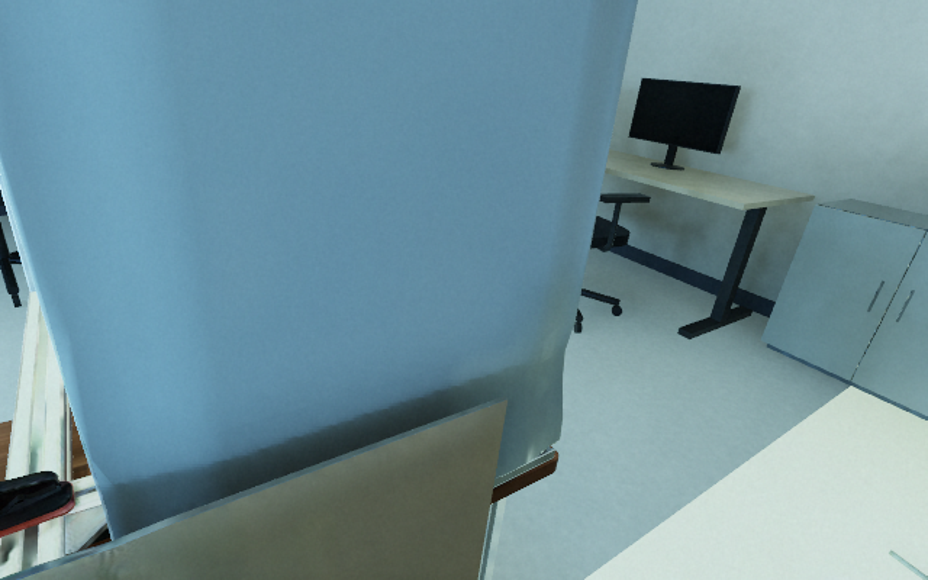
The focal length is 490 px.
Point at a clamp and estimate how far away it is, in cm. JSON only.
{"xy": [25, 502], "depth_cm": 37.8}
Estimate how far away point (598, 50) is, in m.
0.352
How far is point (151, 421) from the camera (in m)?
0.266
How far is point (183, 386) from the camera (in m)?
0.266
